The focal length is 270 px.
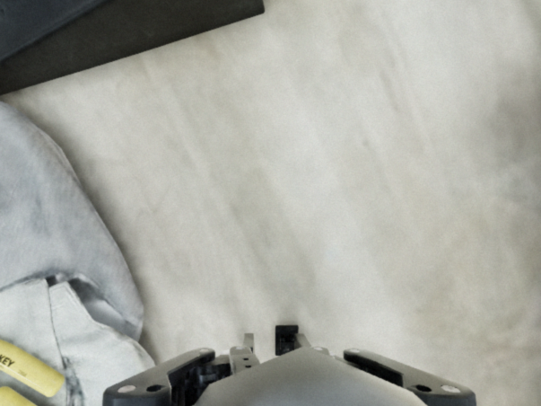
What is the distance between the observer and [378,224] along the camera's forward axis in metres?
0.189

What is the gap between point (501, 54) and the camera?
19.2 centimetres

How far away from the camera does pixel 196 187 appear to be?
0.186m

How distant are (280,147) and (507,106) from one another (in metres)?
0.149

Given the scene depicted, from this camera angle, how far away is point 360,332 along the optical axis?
189mm

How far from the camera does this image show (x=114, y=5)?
0.155 m

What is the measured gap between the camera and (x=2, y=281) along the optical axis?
6.01 inches

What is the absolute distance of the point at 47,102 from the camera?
184mm

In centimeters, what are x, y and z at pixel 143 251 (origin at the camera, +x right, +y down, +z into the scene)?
(-9.3, 3.9, 18.5)

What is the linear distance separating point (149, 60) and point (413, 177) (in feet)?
0.631

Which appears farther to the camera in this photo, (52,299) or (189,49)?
(189,49)

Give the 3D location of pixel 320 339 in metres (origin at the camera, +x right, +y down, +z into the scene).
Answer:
(0.036, 0.104, 0.188)

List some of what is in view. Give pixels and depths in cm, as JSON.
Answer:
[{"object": "grey cloth", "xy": [13, 215], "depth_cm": 15.9}]

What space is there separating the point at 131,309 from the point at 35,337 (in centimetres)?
5.7

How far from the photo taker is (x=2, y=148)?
0.156 m

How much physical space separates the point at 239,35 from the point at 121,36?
0.236 ft

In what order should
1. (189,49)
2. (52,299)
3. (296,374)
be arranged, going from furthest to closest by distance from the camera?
(189,49), (52,299), (296,374)

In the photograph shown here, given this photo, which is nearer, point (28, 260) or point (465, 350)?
point (28, 260)
